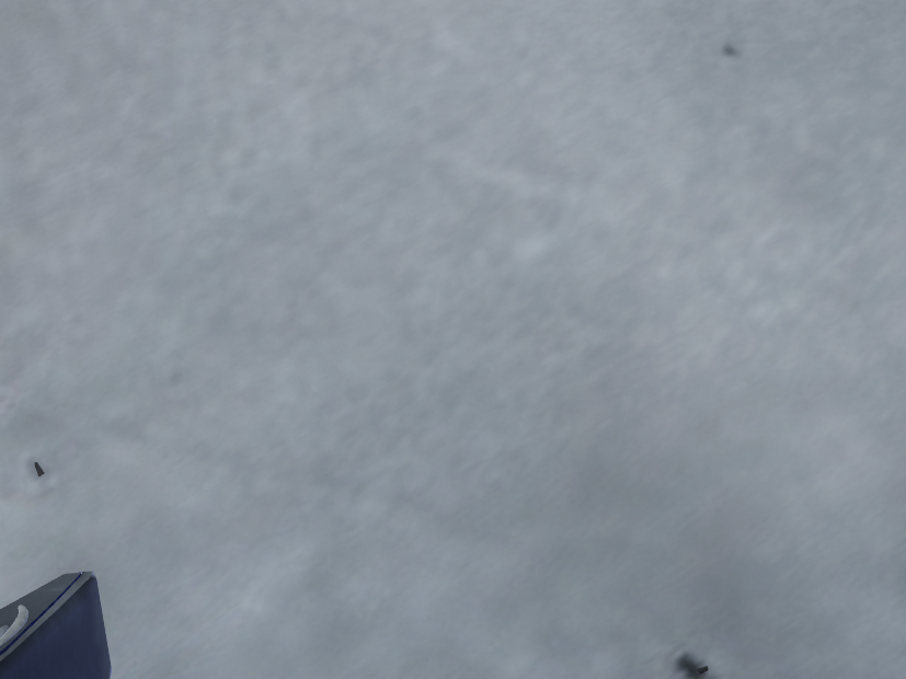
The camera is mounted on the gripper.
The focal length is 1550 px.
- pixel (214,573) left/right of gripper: left
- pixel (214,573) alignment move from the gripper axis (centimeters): 6 to the left, 6 down
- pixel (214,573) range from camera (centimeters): 25
